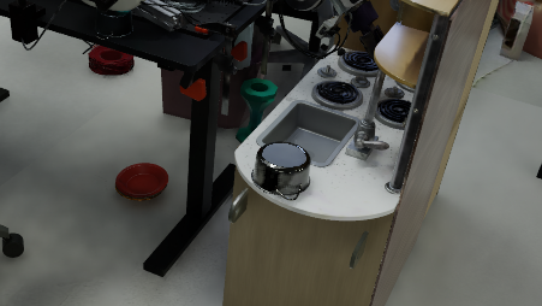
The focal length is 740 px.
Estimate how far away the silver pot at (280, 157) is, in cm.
161.0
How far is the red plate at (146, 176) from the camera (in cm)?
250.5
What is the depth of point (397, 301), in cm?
216.0
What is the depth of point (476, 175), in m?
2.70
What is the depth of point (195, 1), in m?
1.96
